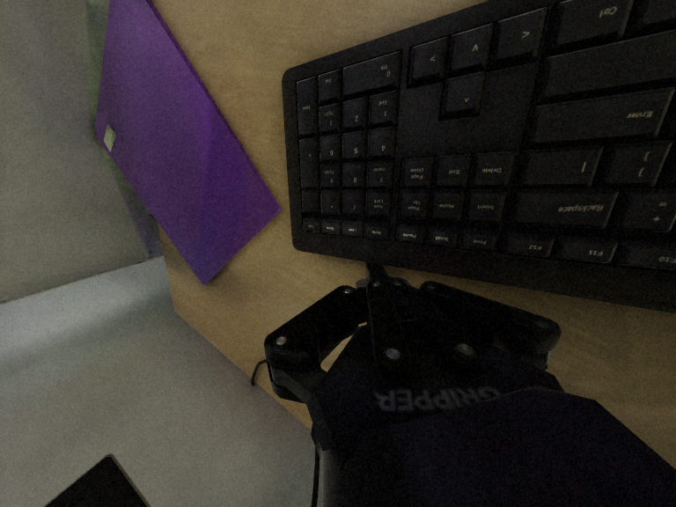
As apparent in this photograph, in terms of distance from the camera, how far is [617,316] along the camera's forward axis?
0.411 feet

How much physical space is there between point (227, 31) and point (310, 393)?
0.921 feet

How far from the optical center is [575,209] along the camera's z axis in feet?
0.325

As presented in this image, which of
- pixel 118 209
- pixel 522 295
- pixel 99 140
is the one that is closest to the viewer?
pixel 522 295

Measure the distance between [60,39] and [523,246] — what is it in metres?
0.565

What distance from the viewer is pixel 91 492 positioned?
87 millimetres

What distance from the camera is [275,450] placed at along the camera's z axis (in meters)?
0.338

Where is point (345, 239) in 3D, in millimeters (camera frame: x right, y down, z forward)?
(6, -11, 166)

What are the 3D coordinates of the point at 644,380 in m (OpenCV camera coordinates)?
(0.190, 0.079, 0.129)

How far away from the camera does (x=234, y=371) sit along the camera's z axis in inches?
16.53

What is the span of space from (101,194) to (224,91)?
356 mm

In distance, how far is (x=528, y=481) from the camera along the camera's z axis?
1.12 inches

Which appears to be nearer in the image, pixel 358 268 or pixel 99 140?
pixel 358 268

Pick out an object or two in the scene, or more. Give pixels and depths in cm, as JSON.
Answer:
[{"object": "purple sheet", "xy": [151, 113], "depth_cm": 25.8}]

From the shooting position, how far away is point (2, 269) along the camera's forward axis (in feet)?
1.039

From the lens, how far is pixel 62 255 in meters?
0.365

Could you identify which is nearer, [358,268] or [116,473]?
[116,473]

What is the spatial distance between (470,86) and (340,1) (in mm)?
109
